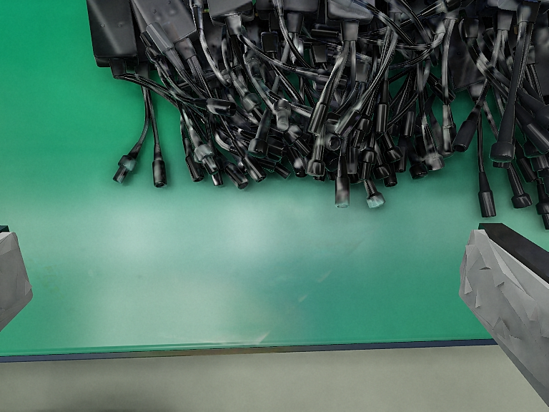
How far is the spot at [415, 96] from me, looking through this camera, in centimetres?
~30.7 cm
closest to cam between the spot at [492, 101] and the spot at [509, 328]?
The spot at [509, 328]
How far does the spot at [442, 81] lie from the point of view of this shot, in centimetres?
~29.8 cm
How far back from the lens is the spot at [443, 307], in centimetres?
~32.0 cm
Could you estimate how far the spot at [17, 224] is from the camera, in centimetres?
~33.0 cm
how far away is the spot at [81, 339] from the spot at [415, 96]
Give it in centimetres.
~34.2 cm
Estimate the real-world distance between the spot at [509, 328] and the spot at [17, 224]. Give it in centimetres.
~37.7 cm
